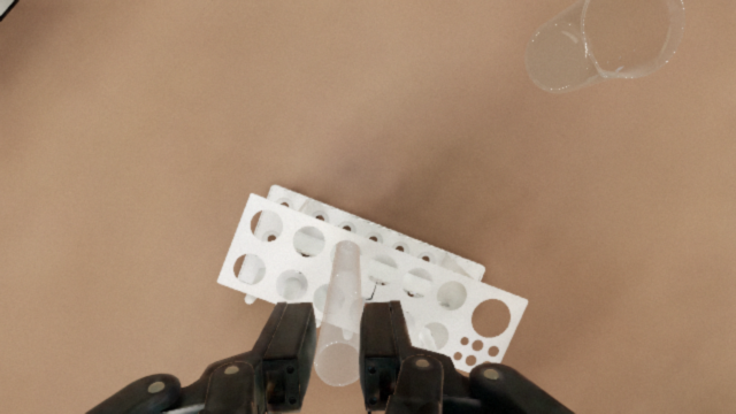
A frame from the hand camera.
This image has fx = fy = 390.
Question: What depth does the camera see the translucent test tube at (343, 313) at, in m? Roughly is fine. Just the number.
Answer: 0.16

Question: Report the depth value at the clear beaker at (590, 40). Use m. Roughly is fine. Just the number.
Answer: 0.37

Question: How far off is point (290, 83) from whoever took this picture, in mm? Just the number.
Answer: 362

